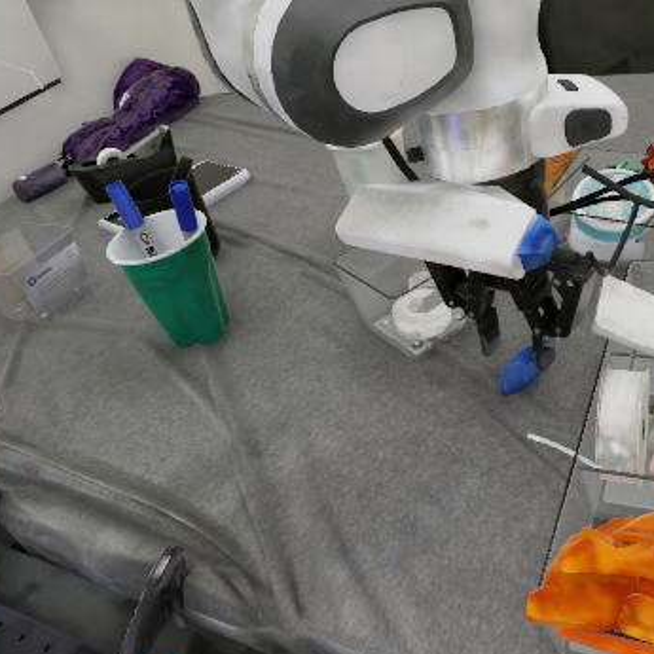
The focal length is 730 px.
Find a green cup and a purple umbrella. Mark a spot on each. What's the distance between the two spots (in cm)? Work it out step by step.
Green cup: at (186, 270), depth ≈ 68.1 cm
Purple umbrella: at (135, 93), depth ≈ 128.7 cm
Difference across the image ≈ 45.9 cm
Depth difference = 128.7 - 68.1 = 60.6 cm
Distance = sqrt(difference across the image^2 + depth difference^2) = sqrt(45.9^2 + 60.6^2) = 76.0 cm
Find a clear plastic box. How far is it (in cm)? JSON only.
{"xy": [36, 273], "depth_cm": 82.1}
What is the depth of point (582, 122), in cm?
45.0
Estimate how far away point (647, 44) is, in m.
1.668
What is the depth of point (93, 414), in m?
0.695
